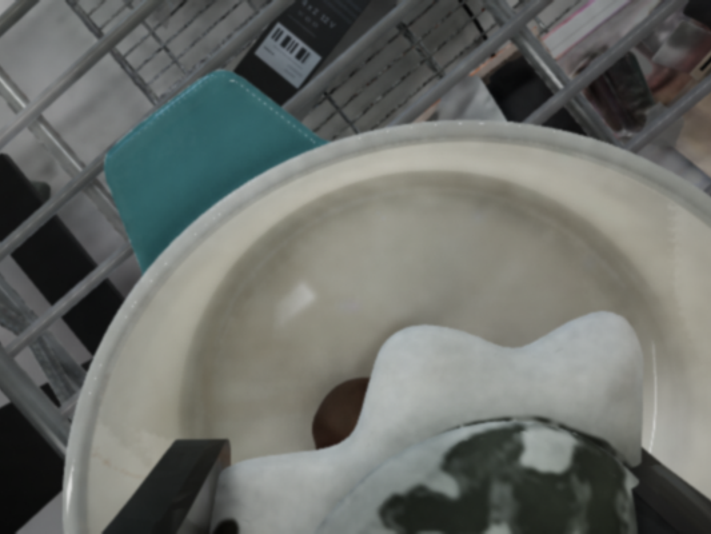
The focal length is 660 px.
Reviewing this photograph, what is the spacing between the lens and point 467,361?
7.9cm

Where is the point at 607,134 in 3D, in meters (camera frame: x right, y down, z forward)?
(0.060, -0.032, 0.160)

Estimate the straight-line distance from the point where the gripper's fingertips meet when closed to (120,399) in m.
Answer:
0.052

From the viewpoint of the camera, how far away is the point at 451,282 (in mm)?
158

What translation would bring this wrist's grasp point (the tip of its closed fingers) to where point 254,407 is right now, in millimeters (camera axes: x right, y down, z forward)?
(-31, 0, 66)

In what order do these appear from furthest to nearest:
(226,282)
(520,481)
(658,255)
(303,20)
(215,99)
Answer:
(303,20) > (226,282) > (658,255) > (215,99) > (520,481)

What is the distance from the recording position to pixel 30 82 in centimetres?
86.5

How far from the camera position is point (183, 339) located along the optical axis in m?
0.145

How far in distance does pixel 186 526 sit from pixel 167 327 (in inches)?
2.54

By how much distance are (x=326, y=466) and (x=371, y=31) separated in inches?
4.33

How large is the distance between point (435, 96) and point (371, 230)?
0.115ft

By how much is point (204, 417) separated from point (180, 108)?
0.084 meters

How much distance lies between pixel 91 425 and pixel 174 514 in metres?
0.044

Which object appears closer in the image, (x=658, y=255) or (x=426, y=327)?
(x=426, y=327)

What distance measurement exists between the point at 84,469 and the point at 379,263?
79 millimetres

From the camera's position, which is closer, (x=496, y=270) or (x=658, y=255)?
(x=658, y=255)

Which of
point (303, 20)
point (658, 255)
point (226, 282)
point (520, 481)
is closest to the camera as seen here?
point (520, 481)

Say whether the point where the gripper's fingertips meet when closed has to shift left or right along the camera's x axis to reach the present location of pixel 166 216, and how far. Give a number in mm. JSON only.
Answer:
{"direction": "left", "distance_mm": 37}

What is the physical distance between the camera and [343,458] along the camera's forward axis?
0.081 meters

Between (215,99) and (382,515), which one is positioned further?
(215,99)

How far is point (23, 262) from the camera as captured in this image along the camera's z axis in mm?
806

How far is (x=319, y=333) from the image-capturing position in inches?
6.27

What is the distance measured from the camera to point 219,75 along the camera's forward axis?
0.104 m

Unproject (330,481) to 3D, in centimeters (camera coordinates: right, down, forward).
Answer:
(-0.3, 2.6, 8.0)

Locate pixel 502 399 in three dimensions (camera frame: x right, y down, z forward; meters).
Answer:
(0.017, 0.015, 0.078)

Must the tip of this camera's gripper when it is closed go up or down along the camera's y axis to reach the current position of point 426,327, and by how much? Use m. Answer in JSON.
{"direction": "up", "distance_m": 0.027}

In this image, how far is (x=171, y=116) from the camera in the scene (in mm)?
105
